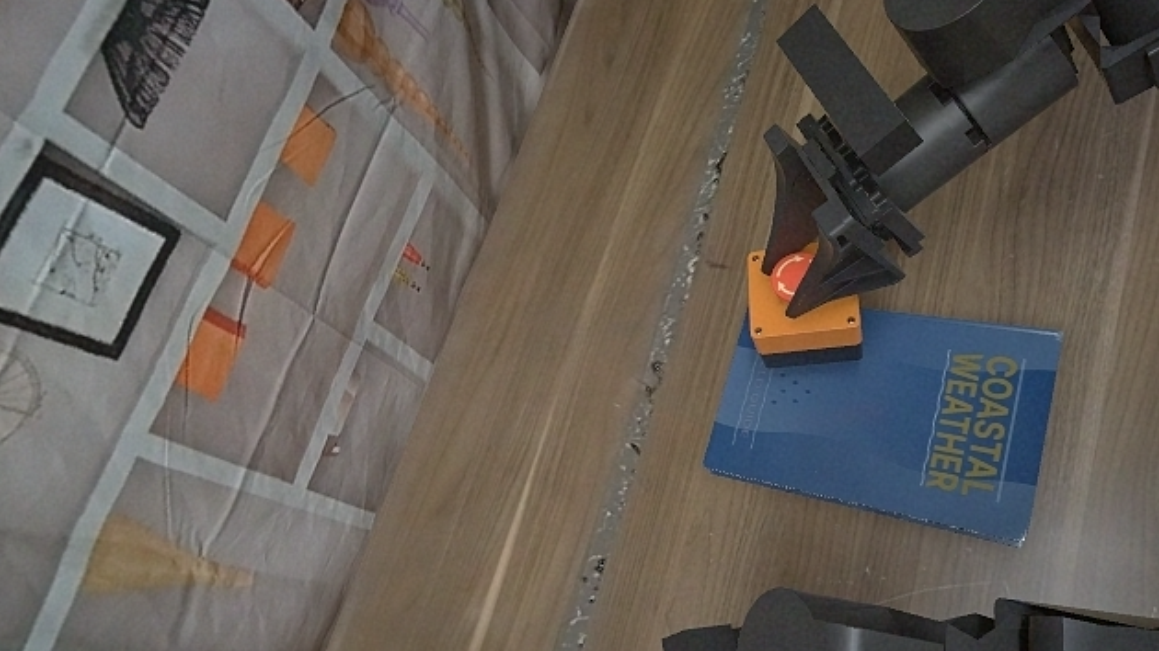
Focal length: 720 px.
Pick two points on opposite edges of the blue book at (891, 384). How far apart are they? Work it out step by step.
True size ≈ 16.5 cm
Opposite edges: (862, 509), (908, 313)
Apparent size = sqrt((908 - 862)^2 + (509 - 313)^2) = 201 px
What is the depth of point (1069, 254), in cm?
57.2
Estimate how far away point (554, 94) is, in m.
0.877
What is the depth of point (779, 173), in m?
0.454
